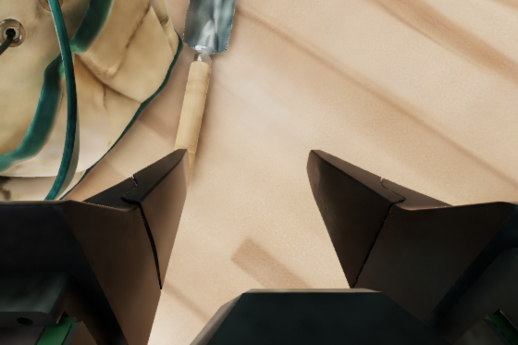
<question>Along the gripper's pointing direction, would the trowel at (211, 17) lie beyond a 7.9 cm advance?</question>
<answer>yep</answer>
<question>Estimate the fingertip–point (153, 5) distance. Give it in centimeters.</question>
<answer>10.1 cm</answer>
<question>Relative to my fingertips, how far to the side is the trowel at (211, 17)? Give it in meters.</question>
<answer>left by 0.023 m</answer>
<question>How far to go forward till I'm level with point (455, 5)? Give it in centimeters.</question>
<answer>11.6 cm</answer>
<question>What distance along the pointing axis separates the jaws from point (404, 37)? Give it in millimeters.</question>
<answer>107 mm</answer>
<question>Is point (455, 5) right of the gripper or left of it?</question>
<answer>right</answer>
